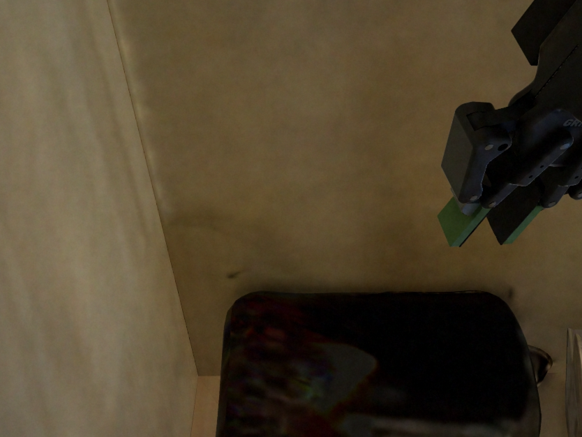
Q1. Estimate, in the real 3D scene, the distance from the surface at (481,385) to the surface at (469,358). (in centimeters) Reply in plain English.
A1. The straight-line distance between the surface at (481,385) and the surface at (469,358) is 2.6 centimetres.

Q2. the depth at the surface at (268,362)? (in centimeters) Reply in plain English.
A2. From the viewpoint of this photo, the surface at (268,362) is 105.0 centimetres away.

Q3. Between the surface at (534,185) and the surface at (315,396), which is further from where the shot was taken? Reply in plain English.
A3. Of the surface at (315,396) and the surface at (534,185), the camera is farther from the surface at (315,396).

Q4. If I'm looking through this camera, how far away is the surface at (467,363)? (in centimeters) Reply in plain English.
A4. From the lens, the surface at (467,363) is about 105.9 centimetres away.

Q5. How far does the surface at (501,110) lie from the point of view of this shot? (in centimeters) Reply in plain English.
A5. In this image, the depth of the surface at (501,110) is roughly 69.8 centimetres.

Q6. Checking: how far is the surface at (481,385) from my camera right now? (in centimeters) Reply in plain English.
A6. In camera coordinates, the surface at (481,385) has a depth of 104.7 centimetres.

Q7. camera to the surface at (469,358) distance pls
(in centimeters) Reply in plain English.
A7. The distance between the lens and the surface at (469,358) is 106.2 centimetres.

